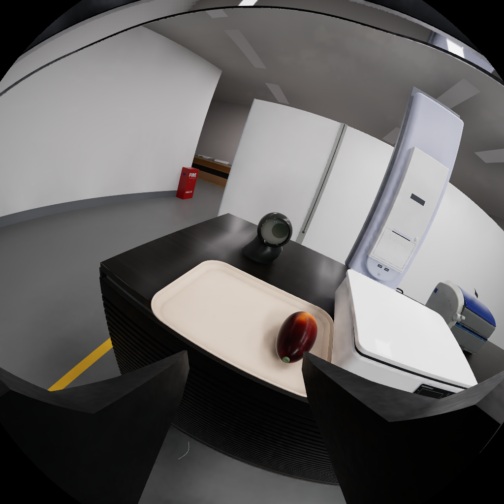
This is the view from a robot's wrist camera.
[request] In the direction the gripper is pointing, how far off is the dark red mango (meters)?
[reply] Roughly 0.216 m.
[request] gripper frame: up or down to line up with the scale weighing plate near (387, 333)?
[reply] Down.
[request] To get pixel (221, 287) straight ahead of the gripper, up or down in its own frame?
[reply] Down.
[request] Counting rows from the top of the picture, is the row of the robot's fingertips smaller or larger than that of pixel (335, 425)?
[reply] Smaller.
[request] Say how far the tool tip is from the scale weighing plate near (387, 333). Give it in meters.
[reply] Roughly 0.335 m.
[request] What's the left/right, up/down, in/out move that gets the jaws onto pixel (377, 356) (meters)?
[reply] Right 0.189 m, down 0.112 m and forward 0.156 m.
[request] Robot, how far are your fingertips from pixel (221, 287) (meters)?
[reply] Roughly 0.373 m.
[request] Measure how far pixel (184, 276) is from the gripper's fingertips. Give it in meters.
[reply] Roughly 0.360 m.
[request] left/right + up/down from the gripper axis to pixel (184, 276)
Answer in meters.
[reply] Left 0.136 m and down 0.018 m.
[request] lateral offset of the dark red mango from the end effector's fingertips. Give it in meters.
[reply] Right 0.080 m.
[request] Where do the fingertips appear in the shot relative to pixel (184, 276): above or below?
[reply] Below.
